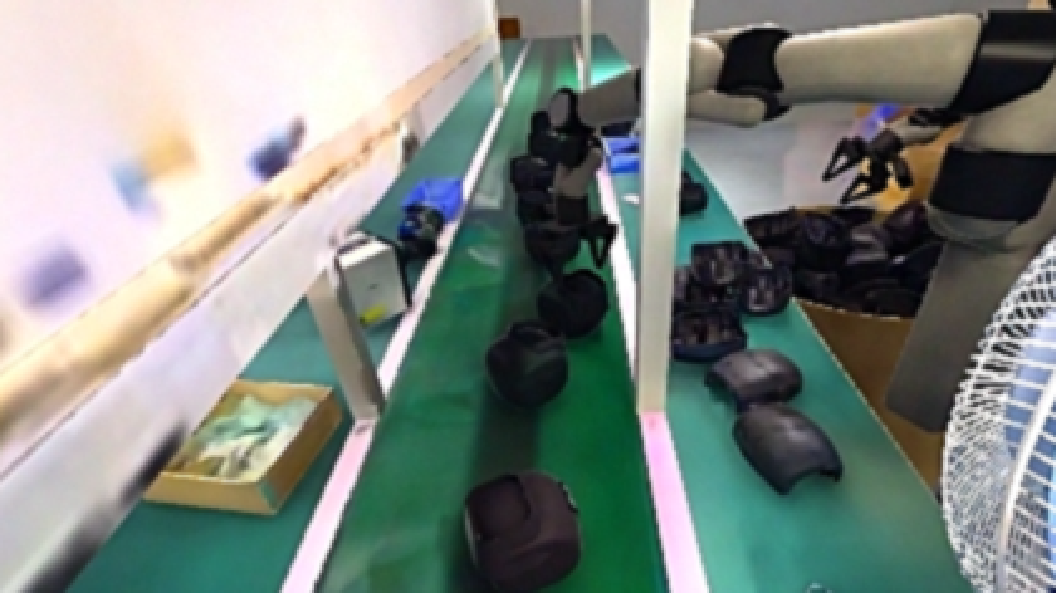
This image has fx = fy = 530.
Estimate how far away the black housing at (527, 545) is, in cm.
55.6
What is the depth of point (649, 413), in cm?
79.9
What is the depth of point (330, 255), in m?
0.662
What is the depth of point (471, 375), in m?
0.902
